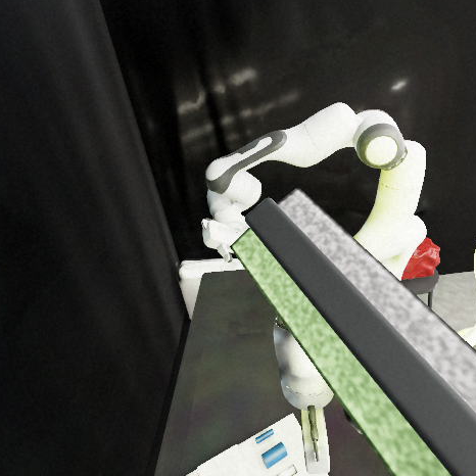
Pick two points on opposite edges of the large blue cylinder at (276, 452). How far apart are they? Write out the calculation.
Actual size ≈ 6.1 cm
Edge pixels: (263, 462), (285, 447)
Size in pixels = sqrt((285 - 263)^2 + (462 - 447)^2) = 27 px
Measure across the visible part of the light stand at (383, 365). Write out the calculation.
Actual size ≈ 13.7 cm
Edge pixels: (344, 408), (433, 311)
Size in pixels = sqrt((433 - 344)^2 + (408 - 311)^2) = 132 px
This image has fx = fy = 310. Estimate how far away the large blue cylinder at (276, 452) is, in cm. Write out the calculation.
Depth = focal length * actual size / size in pixels = 310 * 6.1 / 27 = 70.0 cm
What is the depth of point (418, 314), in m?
0.326
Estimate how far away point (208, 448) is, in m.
0.796
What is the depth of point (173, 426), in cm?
85.1
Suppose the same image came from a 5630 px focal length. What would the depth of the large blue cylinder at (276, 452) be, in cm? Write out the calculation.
Depth = focal length * actual size / size in pixels = 5630 * 6.1 / 27 = 1272.0 cm
